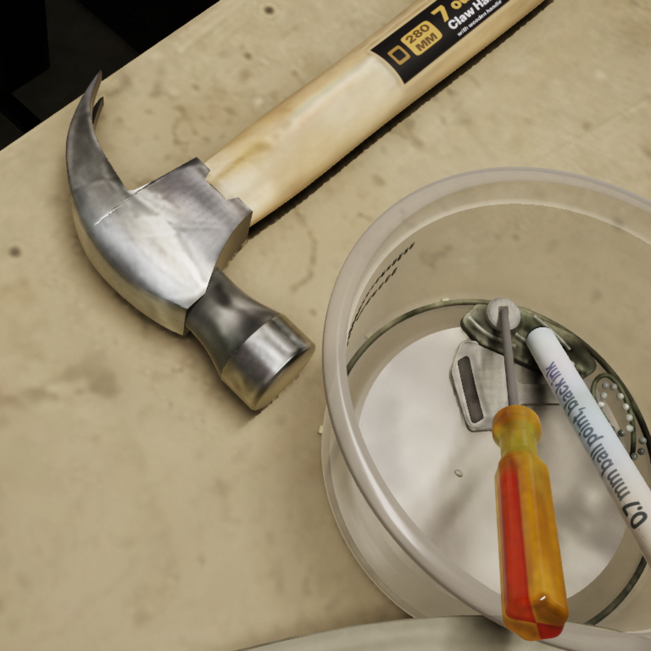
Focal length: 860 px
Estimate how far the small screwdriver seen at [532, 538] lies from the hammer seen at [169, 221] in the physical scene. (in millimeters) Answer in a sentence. It comes to 124 mm.
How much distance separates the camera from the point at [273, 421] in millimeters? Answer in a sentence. Its depth is about 235 mm.
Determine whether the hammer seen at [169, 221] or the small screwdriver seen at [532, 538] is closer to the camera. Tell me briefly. Looks like the small screwdriver.
